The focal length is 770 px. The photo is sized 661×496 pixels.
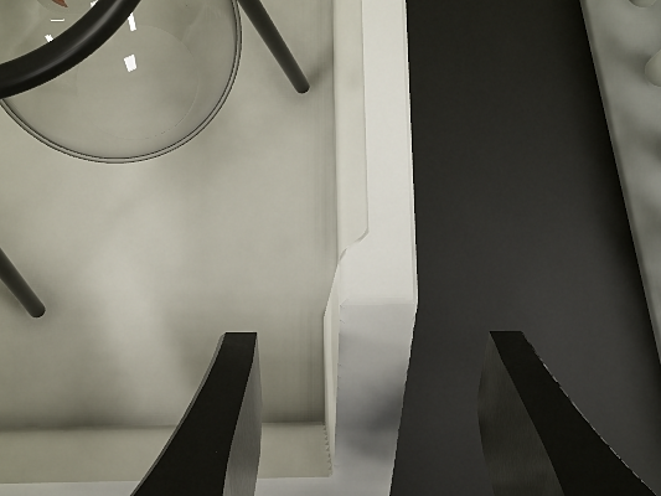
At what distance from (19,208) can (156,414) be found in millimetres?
82

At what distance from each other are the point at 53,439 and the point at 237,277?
7.4 centimetres

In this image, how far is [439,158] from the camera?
0.266 meters

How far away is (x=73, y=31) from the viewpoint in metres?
0.134

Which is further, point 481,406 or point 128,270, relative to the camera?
point 128,270

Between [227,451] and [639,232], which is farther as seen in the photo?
[639,232]

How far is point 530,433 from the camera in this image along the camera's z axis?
4.78 inches

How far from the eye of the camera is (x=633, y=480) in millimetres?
109

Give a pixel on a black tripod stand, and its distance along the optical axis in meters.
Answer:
(62, 52), 0.134 meters

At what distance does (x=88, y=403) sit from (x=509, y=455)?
154 mm

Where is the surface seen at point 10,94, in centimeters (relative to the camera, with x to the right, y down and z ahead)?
(-5.6, -2.7, 13.5)

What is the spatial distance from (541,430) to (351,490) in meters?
0.081

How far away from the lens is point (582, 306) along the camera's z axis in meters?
0.257

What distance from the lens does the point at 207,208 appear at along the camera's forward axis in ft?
0.840

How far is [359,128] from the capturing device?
6.23 inches

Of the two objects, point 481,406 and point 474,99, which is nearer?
point 481,406

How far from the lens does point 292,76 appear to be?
24.8 cm

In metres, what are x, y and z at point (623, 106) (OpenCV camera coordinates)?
(0.101, -0.049, 0.265)
